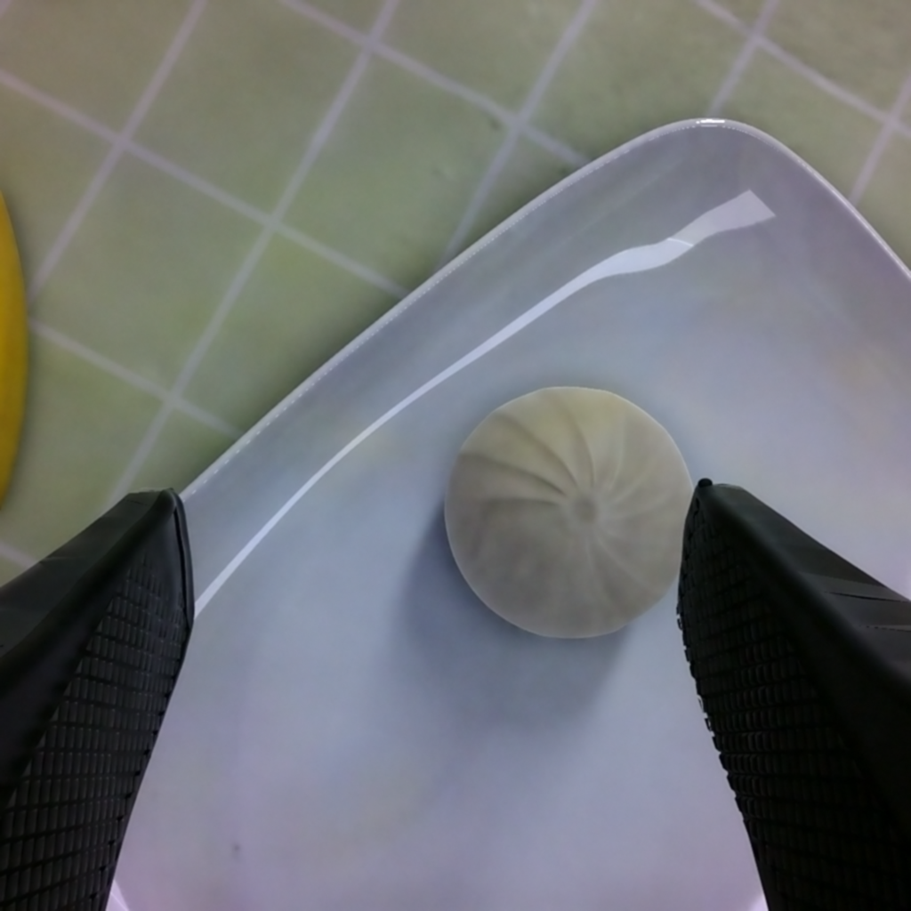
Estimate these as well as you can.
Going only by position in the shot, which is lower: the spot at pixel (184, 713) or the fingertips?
The spot at pixel (184, 713)

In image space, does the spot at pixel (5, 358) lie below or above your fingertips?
Above

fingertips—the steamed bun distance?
2.0 inches

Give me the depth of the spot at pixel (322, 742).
7.8 inches

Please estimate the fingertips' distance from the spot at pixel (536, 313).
3.7 inches

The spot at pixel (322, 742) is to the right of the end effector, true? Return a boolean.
False

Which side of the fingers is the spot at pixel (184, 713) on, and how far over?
Left 2.1 inches

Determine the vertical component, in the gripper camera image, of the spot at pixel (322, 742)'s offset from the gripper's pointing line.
Down 3.2 inches

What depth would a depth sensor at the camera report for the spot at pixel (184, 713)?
7.6 inches

